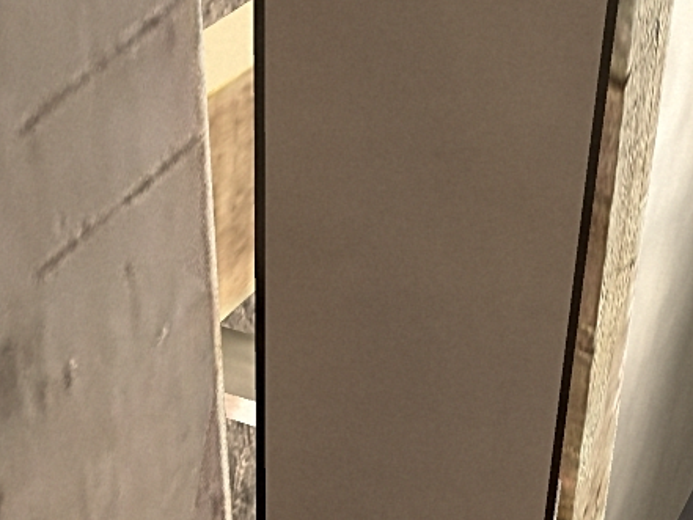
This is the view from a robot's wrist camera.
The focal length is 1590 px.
Input: distance camera the point at (564, 79)
Roughly is fine.
Output: 4cm
Input: what is distance between the point at (41, 41) and the point at (304, 148)
Roughly is fine.
Output: 22cm
Input: If I drew a straight line from the point at (564, 79) to the point at (627, 162), how long would it be? Roughly is fine.
Output: 61cm
Input: In this picture, how far from the camera is the point at (304, 148)? Roughly is fine.
Output: 4cm
Input: Measure how far the point at (7, 209) and the point at (192, 453) are from each other. Roughly is fine.
Output: 11cm
Input: If I'm looking through this camera, how far away is the point at (192, 453)? Roughly is fine.
Output: 36cm
Input: I'm trying to tell which is farther from the camera, the point at (7, 209) or the point at (153, 498).
Output: the point at (153, 498)
Input: Distance of the point at (41, 41) from the lens? Roughly is fine.
Output: 26cm
